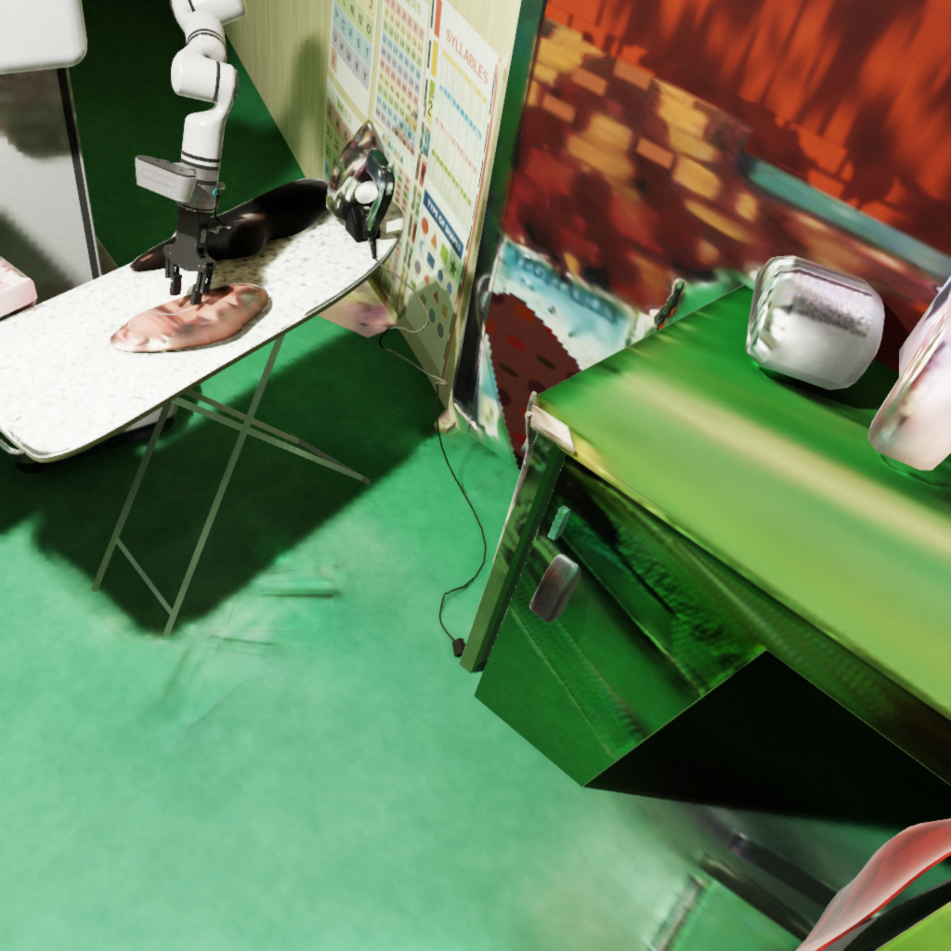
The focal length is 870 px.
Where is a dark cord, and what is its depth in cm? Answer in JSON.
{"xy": [458, 651], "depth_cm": 190.8}
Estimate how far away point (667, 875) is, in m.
1.689
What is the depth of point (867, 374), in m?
1.509
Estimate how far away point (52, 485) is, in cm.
202.4
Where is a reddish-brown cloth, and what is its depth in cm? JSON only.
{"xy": [173, 332], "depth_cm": 139.6}
